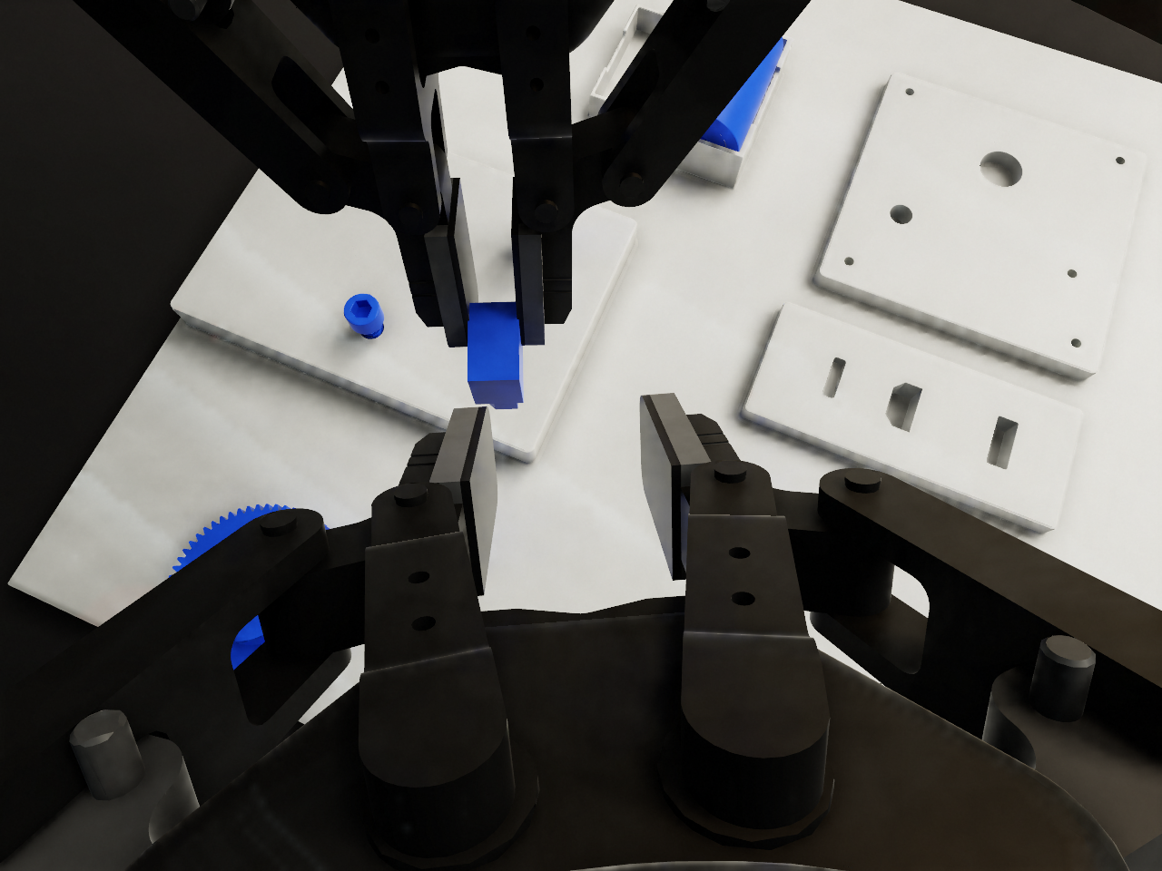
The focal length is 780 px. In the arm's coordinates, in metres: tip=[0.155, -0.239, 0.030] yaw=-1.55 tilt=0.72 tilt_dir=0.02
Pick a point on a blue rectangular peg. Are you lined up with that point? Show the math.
Blue rectangular peg: at (487, 319)
Going straight down, the gripper lands at: (571, 559)
Gap right in the image: about -0.016 m
Gap up in the image: about 0.043 m
Image right, in the arm's axes = (cos(yaw), sin(yaw)) = (cos(-1.55), sin(-1.55)) = (0.021, -1.000)
Image up, in the arm's axes = (-sin(yaw), cos(yaw)) = (1.000, 0.021)
Move = gap right * image right + gap up * image up = -0.016 * (0.021, -1.000) + 0.043 * (1.000, 0.021) = (0.043, 0.017) m
New position = tip + move = (0.155, -0.239) + (0.043, 0.017) = (0.198, -0.222) m
Length of the move = sqrt(0.043^2 + 0.017^2) = 0.046 m
Lined up (within 0.02 m)? 0.046 >= 0.02, so no
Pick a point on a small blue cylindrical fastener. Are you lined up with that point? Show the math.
Small blue cylindrical fastener: at (360, 305)
Going straight down, the gripper lands at: (571, 559)
Gap right in the image: about -0.069 m
Gap up in the image: about 0.093 m
Image right, in the arm's axes = (cos(yaw), sin(yaw)) = (cos(-1.55), sin(-1.55)) = (0.021, -1.000)
Image up, in the arm's axes = (-sin(yaw), cos(yaw)) = (1.000, 0.021)
Move = gap right * image right + gap up * image up = -0.069 * (0.021, -1.000) + 0.093 * (1.000, 0.021) = (0.092, 0.071) m
New position = tip + move = (0.155, -0.239) + (0.092, 0.071) = (0.247, -0.168) m
Length of the move = sqrt(0.092^2 + 0.071^2) = 0.116 m
Lined up (within 0.02 m)? 0.116 >= 0.02, so no
